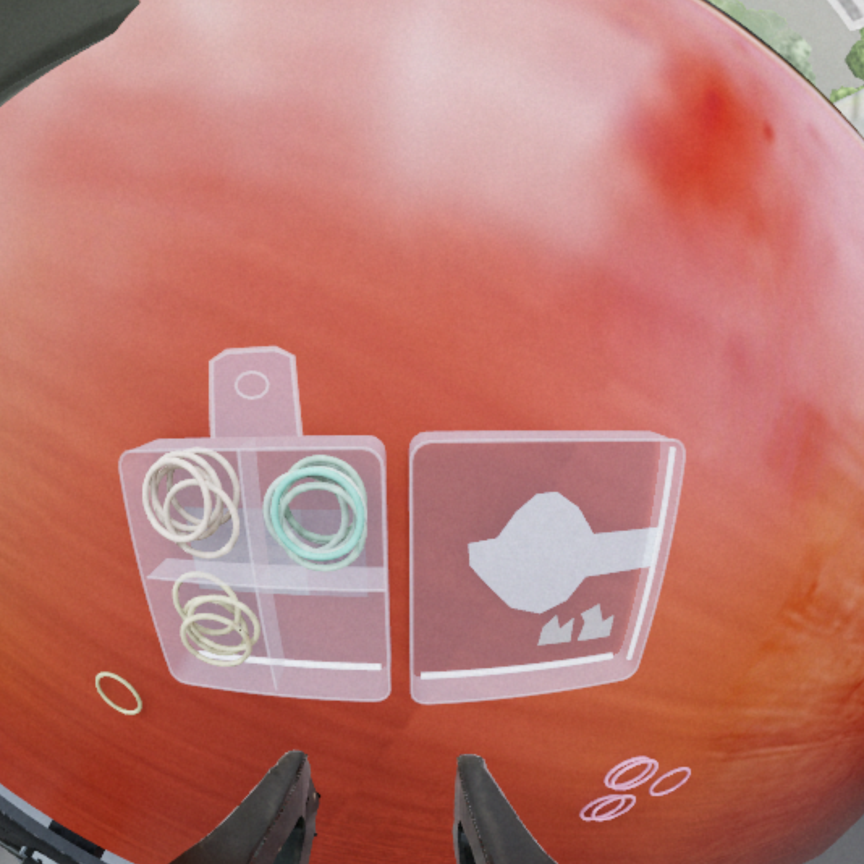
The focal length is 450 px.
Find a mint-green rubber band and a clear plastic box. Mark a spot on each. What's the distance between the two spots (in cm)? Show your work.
Mint-green rubber band: at (337, 555), depth ≈ 9.3 cm
Clear plastic box: at (513, 578), depth ≈ 10.7 cm
Gap in the image plane ≈ 4.2 cm
Depth gap = 10.7 − 9.3 = 1.4 cm
Straight-line distance = √(gap in the image plane² + depth gap²) = √(4.2² + 1.4²) = 4.4 cm
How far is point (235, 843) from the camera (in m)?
0.04
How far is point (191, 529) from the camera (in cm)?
9.9
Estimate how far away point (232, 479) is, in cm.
10.0
